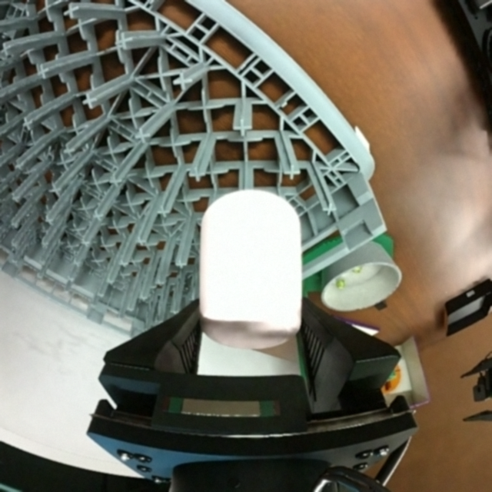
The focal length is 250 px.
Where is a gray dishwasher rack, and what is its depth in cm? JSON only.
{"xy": [96, 275], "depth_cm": 43.3}
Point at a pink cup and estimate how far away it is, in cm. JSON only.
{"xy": [267, 264], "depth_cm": 13.2}
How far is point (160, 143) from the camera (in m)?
0.24
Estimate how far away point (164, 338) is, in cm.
9.1
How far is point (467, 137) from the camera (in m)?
0.23
